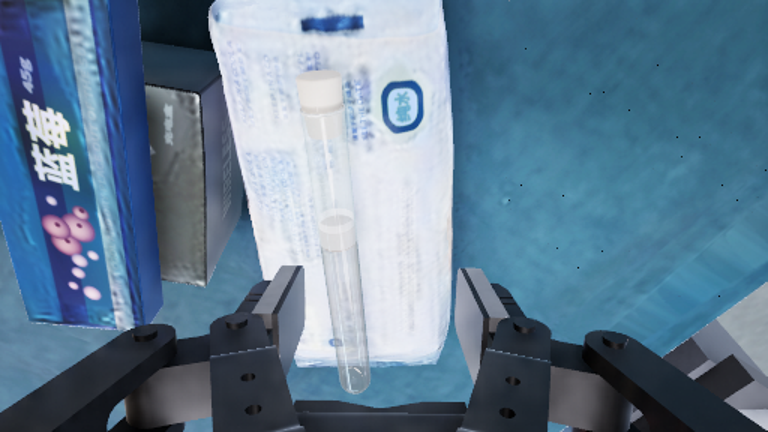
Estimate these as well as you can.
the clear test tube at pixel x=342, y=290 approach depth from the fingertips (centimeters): 10
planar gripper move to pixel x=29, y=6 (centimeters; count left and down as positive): +12, -9
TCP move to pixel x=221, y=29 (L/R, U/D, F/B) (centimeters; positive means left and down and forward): +7, -9, +10
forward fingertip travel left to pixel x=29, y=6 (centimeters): 4
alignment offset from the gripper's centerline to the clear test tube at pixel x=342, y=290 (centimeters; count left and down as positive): +2, +4
